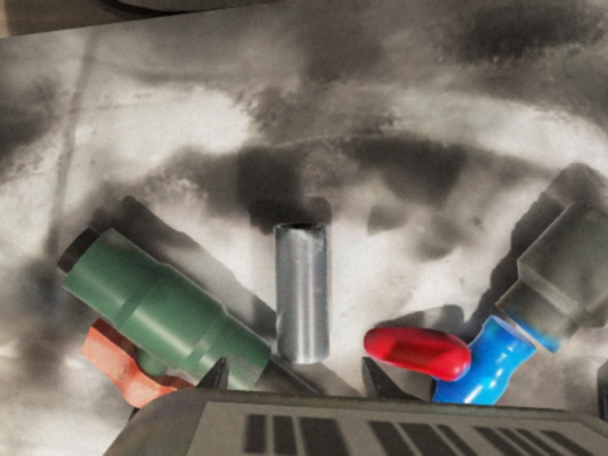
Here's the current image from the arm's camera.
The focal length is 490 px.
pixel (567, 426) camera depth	0.037 metres.
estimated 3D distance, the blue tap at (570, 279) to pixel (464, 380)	0.065 metres.
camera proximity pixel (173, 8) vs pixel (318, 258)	Pixel (318, 258).
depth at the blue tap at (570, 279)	0.206 metres.
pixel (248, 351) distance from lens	0.218 metres.
